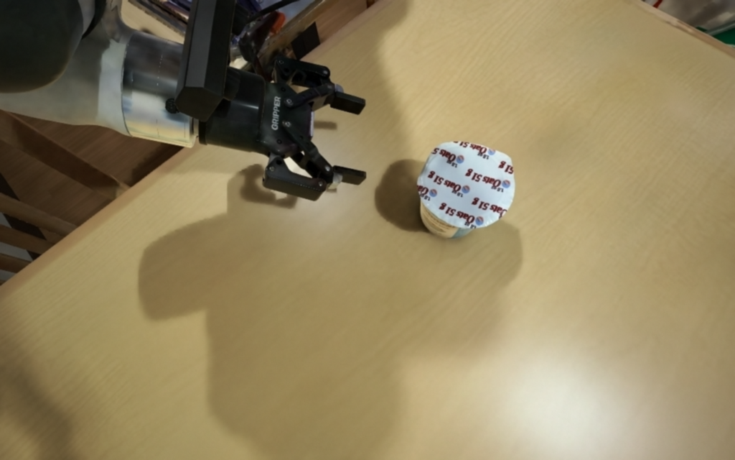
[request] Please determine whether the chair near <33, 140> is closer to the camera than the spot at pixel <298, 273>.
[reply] no
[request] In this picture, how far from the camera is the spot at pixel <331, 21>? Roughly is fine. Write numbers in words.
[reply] one hundred fifty-seven centimetres
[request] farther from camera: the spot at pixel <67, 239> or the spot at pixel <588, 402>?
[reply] the spot at pixel <67, 239>
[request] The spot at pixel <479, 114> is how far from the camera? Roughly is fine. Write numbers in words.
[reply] forty-five centimetres
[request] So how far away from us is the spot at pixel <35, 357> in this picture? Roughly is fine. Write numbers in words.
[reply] thirty-eight centimetres
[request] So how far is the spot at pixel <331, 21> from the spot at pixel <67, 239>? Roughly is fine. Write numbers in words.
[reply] one hundred fifty-six centimetres
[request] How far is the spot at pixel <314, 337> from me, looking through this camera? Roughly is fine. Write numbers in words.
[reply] thirty-seven centimetres
